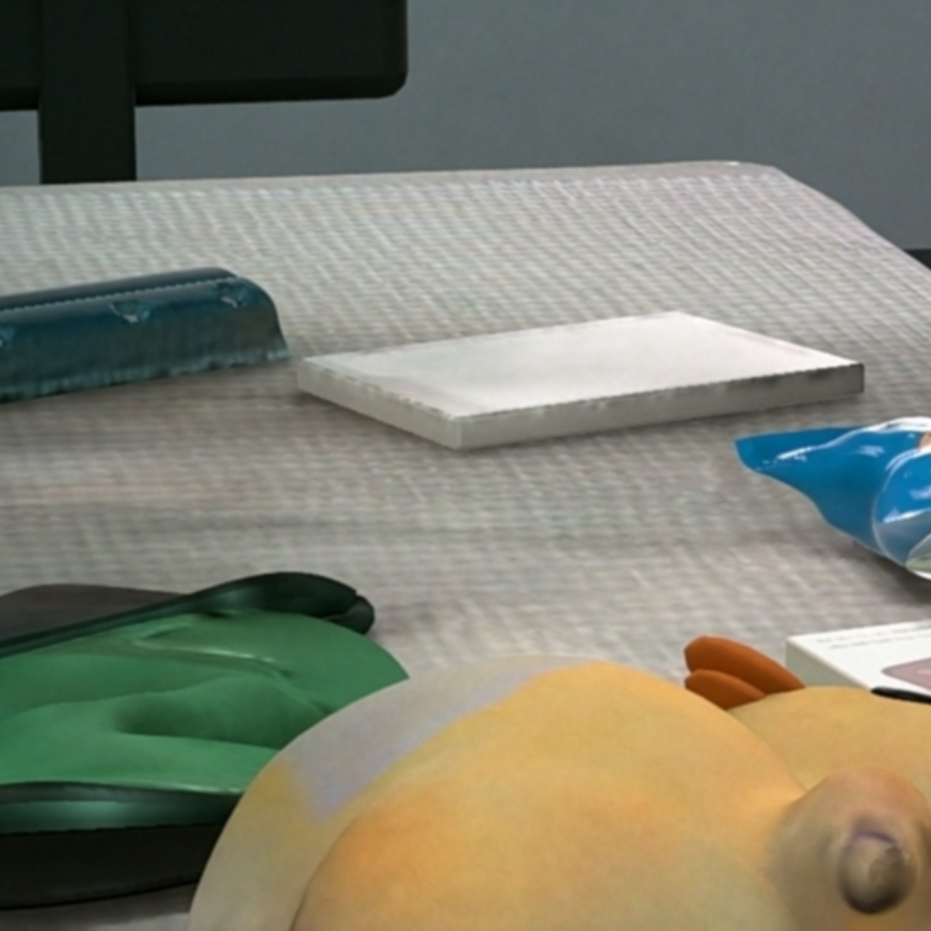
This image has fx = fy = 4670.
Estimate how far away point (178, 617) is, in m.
1.11
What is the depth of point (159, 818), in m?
0.93
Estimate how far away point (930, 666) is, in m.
1.02
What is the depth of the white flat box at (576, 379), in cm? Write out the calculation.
Actual span ≈ 14.8 cm
Edge pixels: (349, 408), (814, 349)
Apparent span = √((814 - 349)² + (408 - 349)²) = 469 px
Distance from the camera = focal length · actual span / apparent span = 4670 · 14.8 / 469 = 147.4 cm
